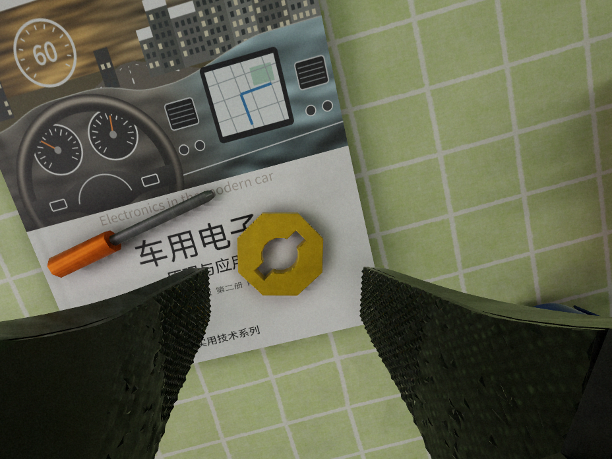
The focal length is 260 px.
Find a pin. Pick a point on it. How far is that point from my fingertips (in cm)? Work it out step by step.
Where the fingertips would meet: at (286, 291), depth ≈ 9.8 cm
Pin: at (84, 256), depth ≈ 13.5 cm
Ahead = object depth - fingertip depth = 13.5 - 9.8 = 3.7 cm
Right of the fingertips ≈ -10.3 cm
Down from the fingertips ≈ -0.8 cm
Straight-line distance = √(ahead² + right² + down²) = √(3.7² + (-10.3)² + (-0.8)²) = 11.0 cm
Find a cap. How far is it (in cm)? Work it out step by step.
Pixel: (299, 273)
Opposite edges: (237, 254), (322, 254)
Size in the image = 322 - 237 = 85 px
Real size ≈ 4.6 cm
Distance from the camera = focal length · real size / size in the image = 260 · 4.6 / 85 = 14.1 cm
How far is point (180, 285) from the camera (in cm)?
7.3
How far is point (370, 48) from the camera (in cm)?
15.0
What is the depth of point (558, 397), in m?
0.03
